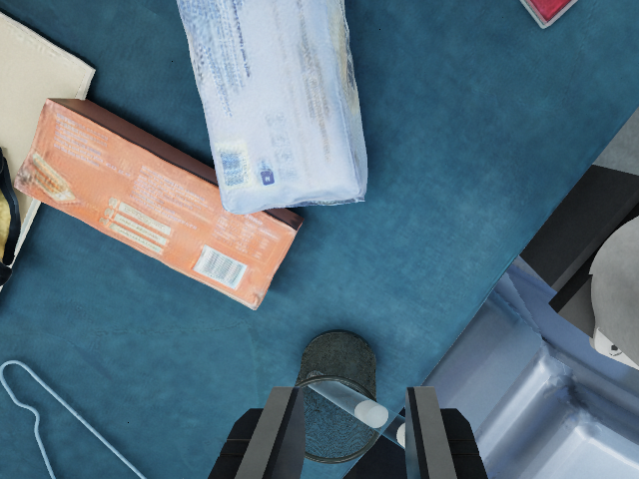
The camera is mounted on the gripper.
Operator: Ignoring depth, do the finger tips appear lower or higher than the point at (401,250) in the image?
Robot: lower
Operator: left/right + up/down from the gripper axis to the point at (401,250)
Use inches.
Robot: 1.2 inches to the right, 2.3 inches down
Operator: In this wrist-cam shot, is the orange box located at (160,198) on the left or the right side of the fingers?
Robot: left
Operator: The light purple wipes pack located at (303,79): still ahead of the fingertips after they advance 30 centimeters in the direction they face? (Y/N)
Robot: N
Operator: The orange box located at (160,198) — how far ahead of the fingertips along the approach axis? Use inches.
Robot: 11.0 inches
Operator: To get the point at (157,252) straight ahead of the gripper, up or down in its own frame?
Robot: down
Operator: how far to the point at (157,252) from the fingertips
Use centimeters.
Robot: 34.4 centimeters
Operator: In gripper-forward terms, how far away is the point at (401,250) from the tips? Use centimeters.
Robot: 33.4 centimeters
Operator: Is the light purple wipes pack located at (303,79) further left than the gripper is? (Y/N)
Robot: Y
